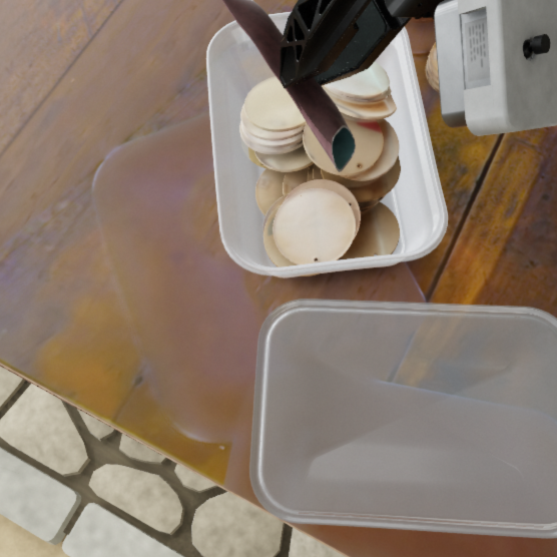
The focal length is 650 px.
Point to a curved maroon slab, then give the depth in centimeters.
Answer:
(320, 113), 29.6 centimeters

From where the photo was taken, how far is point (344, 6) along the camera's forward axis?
25.3 centimetres

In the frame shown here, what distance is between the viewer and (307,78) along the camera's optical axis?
29.0cm

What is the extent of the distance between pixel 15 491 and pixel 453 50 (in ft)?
3.460

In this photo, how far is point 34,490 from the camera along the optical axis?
104.8 cm

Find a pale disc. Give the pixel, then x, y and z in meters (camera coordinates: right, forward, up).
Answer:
(269, 136), at (-0.005, 0.395, 0.086)

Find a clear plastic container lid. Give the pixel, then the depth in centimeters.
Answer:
[334, 376], 36.1 centimeters

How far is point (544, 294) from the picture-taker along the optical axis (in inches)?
14.83

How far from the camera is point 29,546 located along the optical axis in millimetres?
1033

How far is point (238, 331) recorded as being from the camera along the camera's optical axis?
0.376 m

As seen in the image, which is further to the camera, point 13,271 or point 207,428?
point 13,271

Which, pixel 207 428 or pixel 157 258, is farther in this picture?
pixel 157 258

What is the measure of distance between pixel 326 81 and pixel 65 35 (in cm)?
25.6

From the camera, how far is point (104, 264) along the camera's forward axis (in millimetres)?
397

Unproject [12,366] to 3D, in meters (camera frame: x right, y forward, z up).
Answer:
(-0.154, 0.373, -0.051)

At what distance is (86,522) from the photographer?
40.47 inches

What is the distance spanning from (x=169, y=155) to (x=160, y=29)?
109mm

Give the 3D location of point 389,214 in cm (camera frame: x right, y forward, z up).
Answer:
(6.8, 39.6, 3.9)

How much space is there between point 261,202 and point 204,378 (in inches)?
4.53

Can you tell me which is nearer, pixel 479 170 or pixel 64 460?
pixel 479 170
